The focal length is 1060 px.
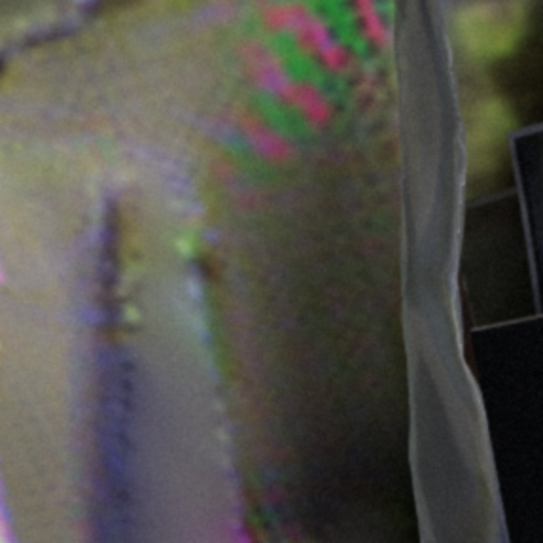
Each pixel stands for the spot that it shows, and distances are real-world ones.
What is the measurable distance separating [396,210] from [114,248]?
0.117ft

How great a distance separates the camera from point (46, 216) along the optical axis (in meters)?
0.133

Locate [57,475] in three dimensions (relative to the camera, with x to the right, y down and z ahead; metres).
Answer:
(-0.029, 0.028, 0.144)

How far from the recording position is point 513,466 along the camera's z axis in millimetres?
101

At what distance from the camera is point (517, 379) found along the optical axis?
9.9 centimetres

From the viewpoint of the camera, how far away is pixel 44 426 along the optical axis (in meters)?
0.142

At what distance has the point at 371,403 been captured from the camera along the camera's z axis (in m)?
0.139

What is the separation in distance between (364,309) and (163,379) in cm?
2.8

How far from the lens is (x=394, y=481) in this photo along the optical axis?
0.466ft

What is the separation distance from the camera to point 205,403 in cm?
14.0

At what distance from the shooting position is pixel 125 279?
5.32 inches

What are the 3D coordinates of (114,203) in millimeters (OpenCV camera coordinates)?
(-20, -8, 132)

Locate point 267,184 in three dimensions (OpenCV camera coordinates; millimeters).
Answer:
(0, -11, 131)

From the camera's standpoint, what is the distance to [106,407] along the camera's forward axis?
141mm
